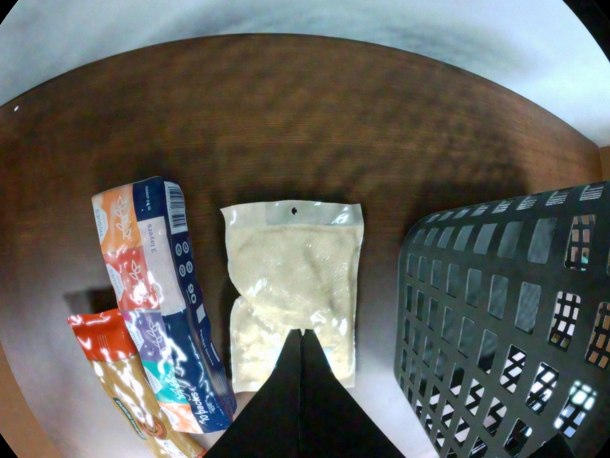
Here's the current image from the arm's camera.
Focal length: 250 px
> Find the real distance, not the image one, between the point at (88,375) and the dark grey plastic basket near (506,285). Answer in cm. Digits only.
60.5
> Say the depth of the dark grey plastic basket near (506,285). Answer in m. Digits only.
0.278
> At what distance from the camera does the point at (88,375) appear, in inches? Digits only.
8.5
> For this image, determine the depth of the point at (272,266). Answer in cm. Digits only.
22.9
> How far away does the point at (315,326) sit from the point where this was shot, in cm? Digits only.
24.2
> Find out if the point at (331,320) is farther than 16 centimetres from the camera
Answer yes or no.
Yes
